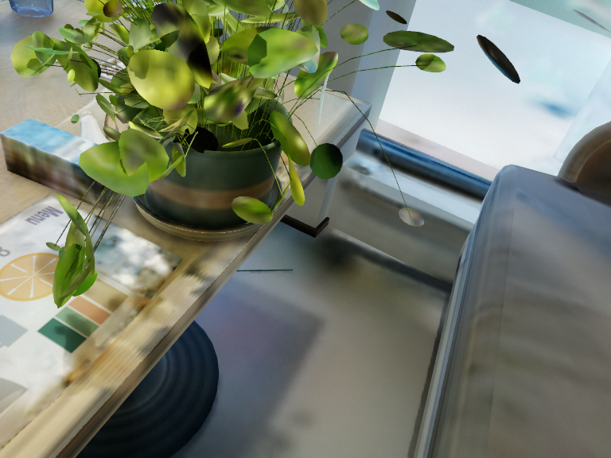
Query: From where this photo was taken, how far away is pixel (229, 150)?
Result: 38.8 centimetres
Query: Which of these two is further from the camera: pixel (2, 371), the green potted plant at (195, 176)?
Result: The green potted plant at (195, 176)
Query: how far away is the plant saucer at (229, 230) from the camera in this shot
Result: 42.2 centimetres
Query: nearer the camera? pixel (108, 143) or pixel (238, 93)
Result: Pixel (108, 143)
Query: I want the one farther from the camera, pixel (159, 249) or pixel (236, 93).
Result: Pixel (159, 249)
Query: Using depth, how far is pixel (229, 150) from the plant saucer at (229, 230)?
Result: 7.6 centimetres
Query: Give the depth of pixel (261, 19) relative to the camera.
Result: 34.6 centimetres
